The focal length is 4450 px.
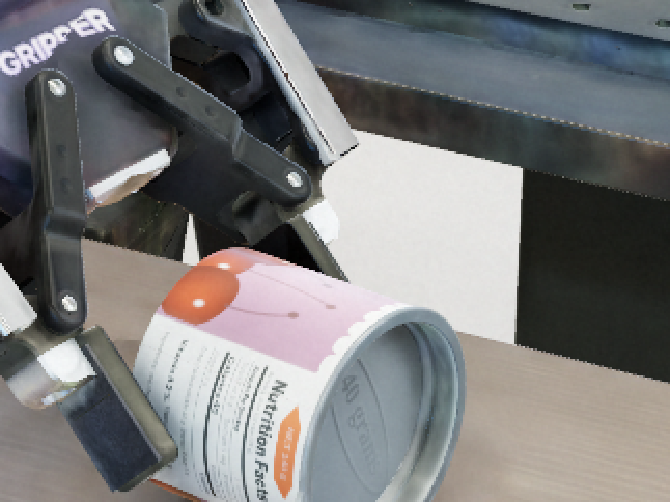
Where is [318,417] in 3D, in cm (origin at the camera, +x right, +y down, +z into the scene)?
(-0.4, 4.0, 105.5)

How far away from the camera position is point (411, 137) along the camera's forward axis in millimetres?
1245

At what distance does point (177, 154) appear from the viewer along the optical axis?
3.708 ft

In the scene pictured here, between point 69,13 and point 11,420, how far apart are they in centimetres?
11.2

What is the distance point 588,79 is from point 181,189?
161 mm

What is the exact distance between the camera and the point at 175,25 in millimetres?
1140

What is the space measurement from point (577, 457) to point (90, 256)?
168 millimetres

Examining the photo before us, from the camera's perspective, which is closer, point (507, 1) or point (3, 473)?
point (3, 473)

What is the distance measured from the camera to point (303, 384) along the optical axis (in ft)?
3.477

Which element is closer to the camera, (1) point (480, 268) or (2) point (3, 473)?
(2) point (3, 473)

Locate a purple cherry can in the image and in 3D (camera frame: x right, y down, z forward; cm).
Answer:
(229, 422), at (-2.5, 4.1, 107.0)

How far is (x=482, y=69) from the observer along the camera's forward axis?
1.251 metres

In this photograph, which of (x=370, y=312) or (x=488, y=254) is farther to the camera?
(x=488, y=254)

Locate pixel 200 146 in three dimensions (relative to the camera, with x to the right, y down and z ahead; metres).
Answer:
(-0.034, -0.026, 1.118)

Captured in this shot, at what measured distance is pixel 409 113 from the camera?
1.242 meters

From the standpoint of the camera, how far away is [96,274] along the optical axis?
1226 mm

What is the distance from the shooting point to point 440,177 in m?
2.959

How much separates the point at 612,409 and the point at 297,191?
0.351 ft
